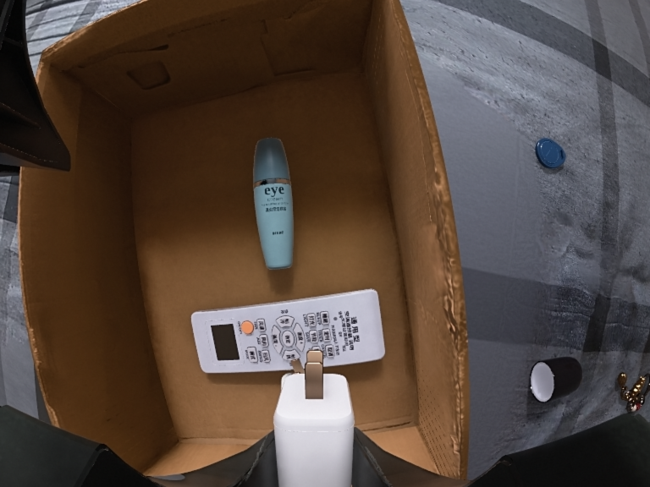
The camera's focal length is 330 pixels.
(1) Is the white air conditioner remote at column 242, row 351 at less than 30 centimeters from the camera?
Solution: yes
(2) how far away is the white charger block at column 318, row 456 from the camera in this shot
I need it in cm. Round it.
Solution: 9 centimeters
(3) What's the depth to the black round cap at column 548, row 375 in cm? Round it.
Solution: 22 centimeters
(4) What distance is the light blue cosmetic bottle at column 278, row 228 from the camera at in cm? Round it.
Solution: 20 centimeters
(5) Camera-to-blue key fob tag at column 553, row 156 range in cm? Round it.
Solution: 23 centimeters
(6) which is deeper the spot at pixel column 10, row 128 or the spot at pixel column 296, row 124
Solution: the spot at pixel column 296, row 124
(7) Calculate the distance from the white charger block at column 318, row 456 to the white air conditioner remote at column 242, row 351. I need it in cm. Round it.
Solution: 13 centimeters
(8) Is the separation between the spot at pixel column 149, row 304 and the camera under 13 centimeters?
Solution: no
